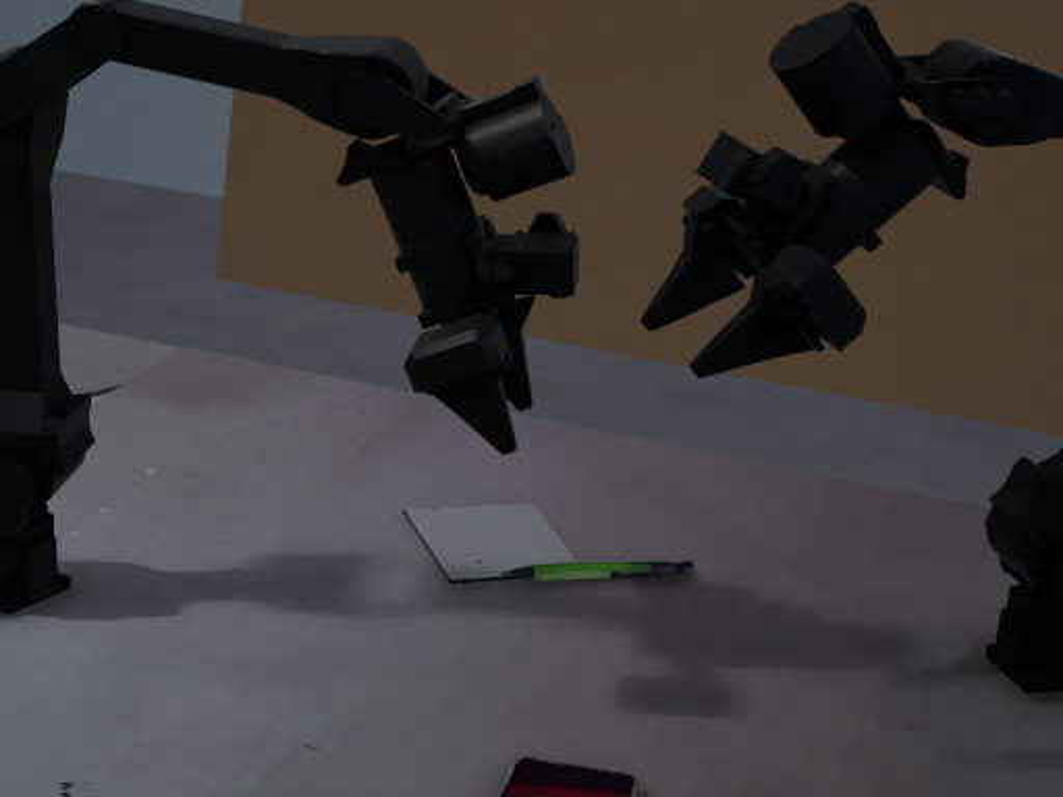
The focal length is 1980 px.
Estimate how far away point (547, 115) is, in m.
1.275
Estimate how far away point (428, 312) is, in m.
1.317
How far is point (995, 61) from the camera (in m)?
1.219
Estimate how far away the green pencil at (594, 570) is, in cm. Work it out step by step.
True size: about 15.4 cm
Edges: (500, 572), (693, 568)
Size in the image = sqrt((693 - 500)^2 + (572 - 568)^2) = 193 px
Distance = focal length * true size / size in the image = 1980 * 15.4 / 193 = 158.0 cm
